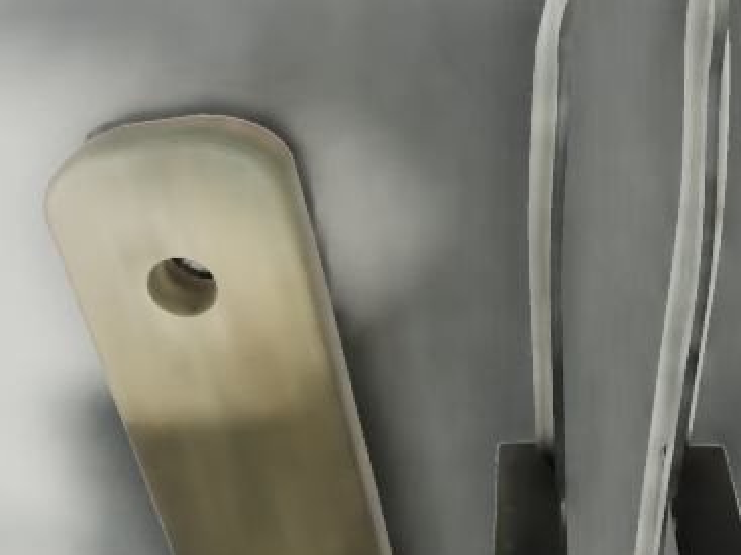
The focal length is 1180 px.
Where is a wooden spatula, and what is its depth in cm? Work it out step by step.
Location: (200, 362)
Endpoints: (111, 390), (336, 331)
Span in pixels = sqrt((336 - 111)^2 + (390 - 331)^2) = 233 px
Physical span: about 2.7 cm
Distance = focal length * physical span / span in pixels = 1180 * 2.7 / 233 = 13.7 cm
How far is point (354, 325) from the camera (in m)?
0.147
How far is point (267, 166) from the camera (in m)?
0.125
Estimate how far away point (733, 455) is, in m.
0.158
